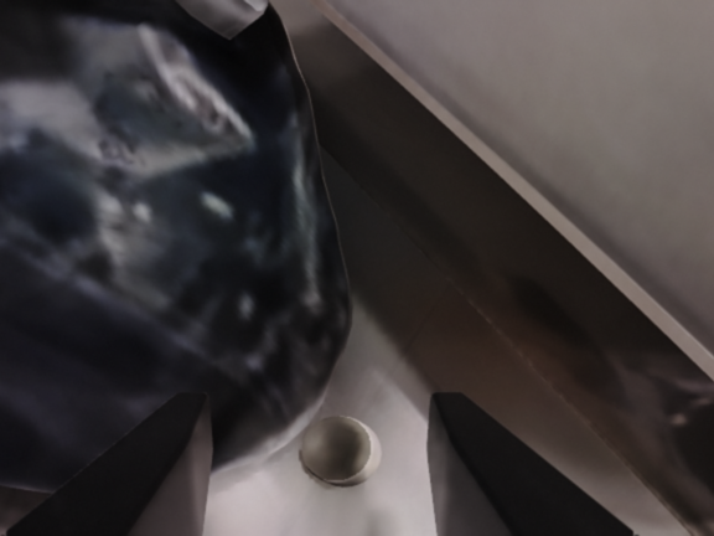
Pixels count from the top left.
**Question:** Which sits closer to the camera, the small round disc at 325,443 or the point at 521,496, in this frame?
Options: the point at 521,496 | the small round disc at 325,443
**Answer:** the point at 521,496

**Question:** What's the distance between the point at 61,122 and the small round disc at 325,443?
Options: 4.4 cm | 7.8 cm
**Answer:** 7.8 cm

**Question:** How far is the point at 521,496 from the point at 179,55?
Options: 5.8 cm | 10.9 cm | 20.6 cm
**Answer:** 10.9 cm

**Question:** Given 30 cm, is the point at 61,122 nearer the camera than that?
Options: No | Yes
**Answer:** Yes

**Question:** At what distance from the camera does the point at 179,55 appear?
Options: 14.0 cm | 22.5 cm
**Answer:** 14.0 cm

